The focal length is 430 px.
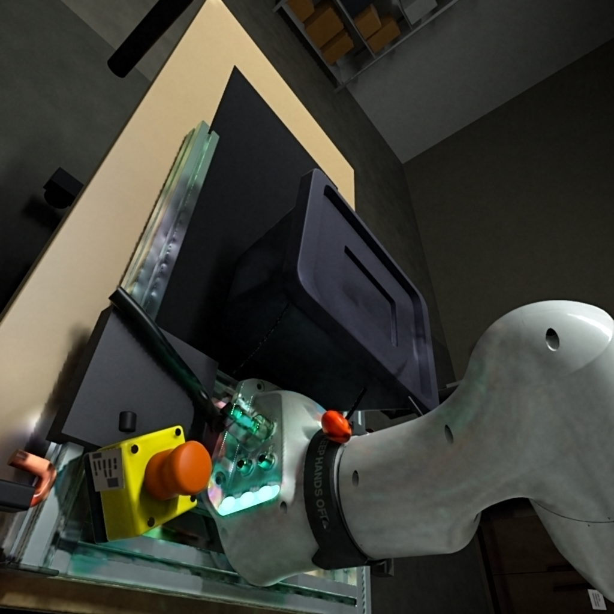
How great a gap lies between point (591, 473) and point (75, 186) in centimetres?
145.5

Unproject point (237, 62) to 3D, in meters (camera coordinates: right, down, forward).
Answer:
(-0.161, -0.564, 0.990)

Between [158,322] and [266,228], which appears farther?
[266,228]

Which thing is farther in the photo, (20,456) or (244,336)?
(244,336)

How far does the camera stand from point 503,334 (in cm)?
28.8

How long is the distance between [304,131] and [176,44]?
419 millimetres

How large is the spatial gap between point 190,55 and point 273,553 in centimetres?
86.1

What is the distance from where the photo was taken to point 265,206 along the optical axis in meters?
0.85

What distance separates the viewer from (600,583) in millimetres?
312

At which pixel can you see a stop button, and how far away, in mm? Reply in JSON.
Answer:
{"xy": [132, 468], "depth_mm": 340}

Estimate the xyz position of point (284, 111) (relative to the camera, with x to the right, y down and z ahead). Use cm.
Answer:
(-5.8, -50.4, 110.6)

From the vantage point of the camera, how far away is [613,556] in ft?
0.94

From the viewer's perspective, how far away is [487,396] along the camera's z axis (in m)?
0.29

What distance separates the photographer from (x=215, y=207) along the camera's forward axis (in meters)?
0.71

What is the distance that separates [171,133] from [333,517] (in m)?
0.62

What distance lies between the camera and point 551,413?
0.26 m

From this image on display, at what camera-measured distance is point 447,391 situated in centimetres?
98.1

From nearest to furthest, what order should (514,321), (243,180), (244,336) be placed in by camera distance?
(514,321), (244,336), (243,180)
